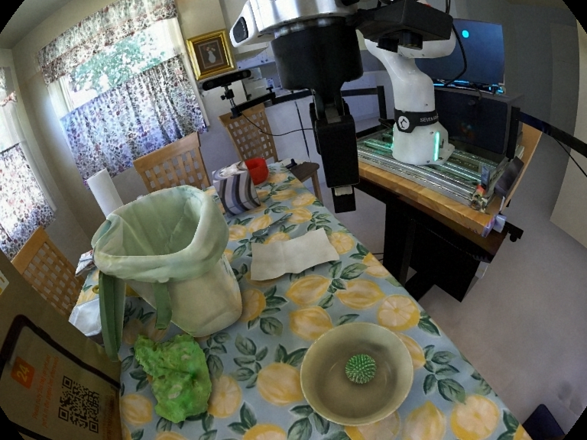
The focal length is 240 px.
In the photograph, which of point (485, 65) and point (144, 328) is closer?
point (144, 328)

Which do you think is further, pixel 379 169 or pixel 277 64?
pixel 379 169

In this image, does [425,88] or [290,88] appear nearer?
[290,88]

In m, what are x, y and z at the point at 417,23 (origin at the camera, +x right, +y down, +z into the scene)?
(0.082, -0.130, 0.105)

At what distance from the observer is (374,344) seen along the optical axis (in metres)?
0.31

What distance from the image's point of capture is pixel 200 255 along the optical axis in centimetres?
28.9

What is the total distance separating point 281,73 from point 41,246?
1489mm

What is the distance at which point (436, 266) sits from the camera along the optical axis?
991mm

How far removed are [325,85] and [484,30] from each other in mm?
821

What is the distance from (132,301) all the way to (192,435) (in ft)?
1.32

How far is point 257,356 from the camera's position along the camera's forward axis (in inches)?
14.05

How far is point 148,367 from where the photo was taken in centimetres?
34.3

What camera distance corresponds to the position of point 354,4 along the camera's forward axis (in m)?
0.13

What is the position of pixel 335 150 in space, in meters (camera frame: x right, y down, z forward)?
(0.029, -0.049, 0.163)

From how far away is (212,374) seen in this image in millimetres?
336

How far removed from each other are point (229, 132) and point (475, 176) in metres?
1.56

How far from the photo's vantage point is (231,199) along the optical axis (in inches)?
28.23
